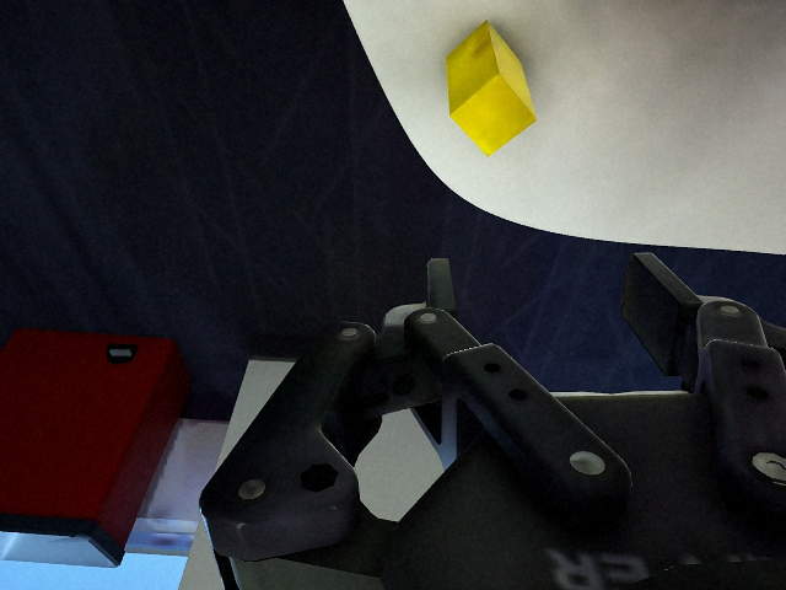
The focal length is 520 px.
[request] how far is the yellow block in front of gripper along the direction its pointing
[reply] 8.9 centimeters
[request] how far is the point at x=657, y=44 in front of gripper along the direction its pointing
[reply] 14.4 centimeters
[request] how far is the point at x=619, y=139 in front of gripper along the direction its pointing
[reply] 16.2 centimeters
[request] how far is the point at x=723, y=160 in front of gripper along the direction its pointing
[reply] 16.6 centimeters
[request] Before approaching the point at x=657, y=44, how far must I move horizontally and vertically to be lined up?
[reply] right 8.2 centimeters, then up 6.7 centimeters
[request] Work out how much the end effector should move sideways and vertically to point at the yellow block.
[reply] left 1.0 centimeters, then up 4.1 centimeters
